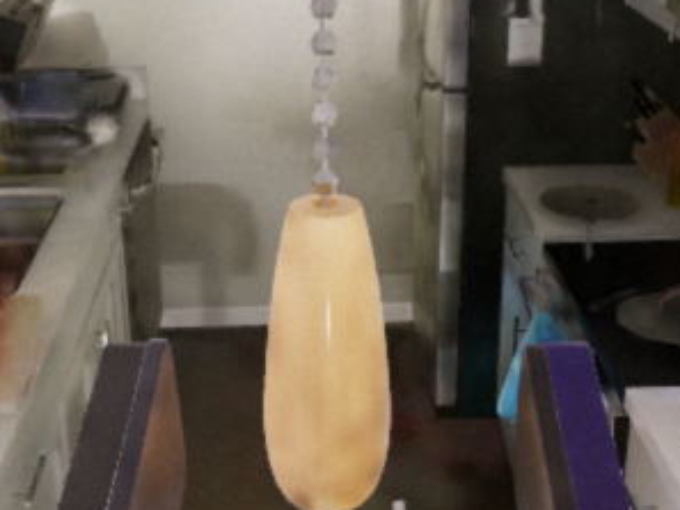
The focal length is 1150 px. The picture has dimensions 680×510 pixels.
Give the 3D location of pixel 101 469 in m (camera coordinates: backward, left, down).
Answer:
(-0.111, 0.023, 0.020)

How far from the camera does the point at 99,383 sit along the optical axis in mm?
121

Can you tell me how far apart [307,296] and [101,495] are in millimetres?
38

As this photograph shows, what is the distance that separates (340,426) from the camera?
0.141 meters

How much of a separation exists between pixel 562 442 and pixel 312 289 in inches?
1.48

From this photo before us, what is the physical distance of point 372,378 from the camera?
0.142 metres

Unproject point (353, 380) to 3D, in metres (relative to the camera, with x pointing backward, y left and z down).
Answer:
(-0.140, -0.002, 0.015)

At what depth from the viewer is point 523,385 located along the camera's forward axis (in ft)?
0.415

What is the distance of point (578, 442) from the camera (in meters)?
0.112

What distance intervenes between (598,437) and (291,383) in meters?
0.042

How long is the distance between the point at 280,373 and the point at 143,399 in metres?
0.027

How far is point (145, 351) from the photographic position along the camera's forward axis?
0.124 m

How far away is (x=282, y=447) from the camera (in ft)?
0.475

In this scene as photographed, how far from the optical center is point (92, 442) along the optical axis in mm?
114

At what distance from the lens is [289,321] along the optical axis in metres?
0.139

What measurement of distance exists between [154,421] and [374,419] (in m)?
0.035

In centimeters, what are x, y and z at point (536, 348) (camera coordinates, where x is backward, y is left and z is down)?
(-12.4, -2.1, 1.0)

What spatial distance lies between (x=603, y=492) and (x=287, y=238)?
49mm
